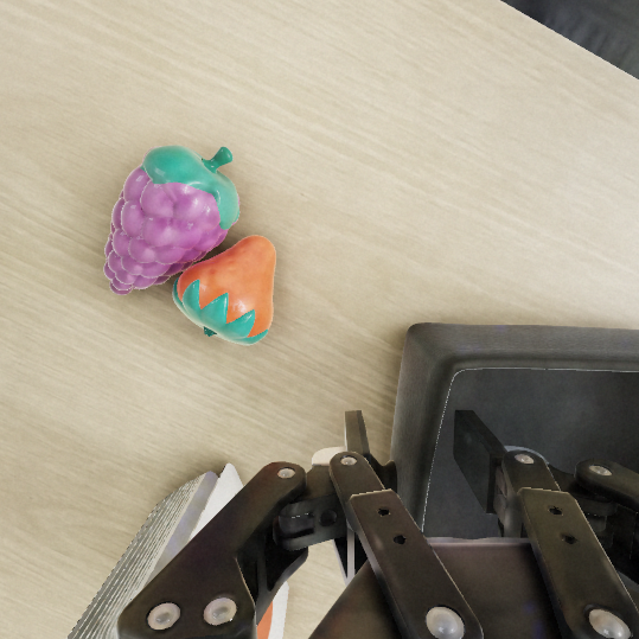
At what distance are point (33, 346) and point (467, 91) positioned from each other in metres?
0.252

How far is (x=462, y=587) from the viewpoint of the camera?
0.075 meters

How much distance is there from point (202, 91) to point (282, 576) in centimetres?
19.7

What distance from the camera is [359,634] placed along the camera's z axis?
0.067 meters

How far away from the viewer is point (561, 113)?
0.181 metres

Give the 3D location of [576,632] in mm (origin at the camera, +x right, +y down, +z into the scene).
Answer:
(40, 48, 60)

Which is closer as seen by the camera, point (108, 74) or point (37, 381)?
point (108, 74)

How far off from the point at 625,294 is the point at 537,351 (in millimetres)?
95

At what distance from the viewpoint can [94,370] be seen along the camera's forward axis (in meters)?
0.212

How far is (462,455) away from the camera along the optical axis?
5.88 inches

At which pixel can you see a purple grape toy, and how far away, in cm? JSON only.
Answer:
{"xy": [180, 210], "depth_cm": 15.2}

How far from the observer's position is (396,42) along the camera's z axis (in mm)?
178

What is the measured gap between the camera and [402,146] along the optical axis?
186 millimetres

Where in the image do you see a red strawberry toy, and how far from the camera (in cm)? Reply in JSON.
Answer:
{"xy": [240, 282], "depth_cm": 16.3}

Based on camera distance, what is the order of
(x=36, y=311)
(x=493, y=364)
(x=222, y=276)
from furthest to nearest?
(x=36, y=311)
(x=222, y=276)
(x=493, y=364)

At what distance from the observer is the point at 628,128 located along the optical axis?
0.181 metres

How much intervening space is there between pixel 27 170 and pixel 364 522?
220mm

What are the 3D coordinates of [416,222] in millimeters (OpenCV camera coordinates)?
(48, -48, 192)

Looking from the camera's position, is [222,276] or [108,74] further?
[108,74]
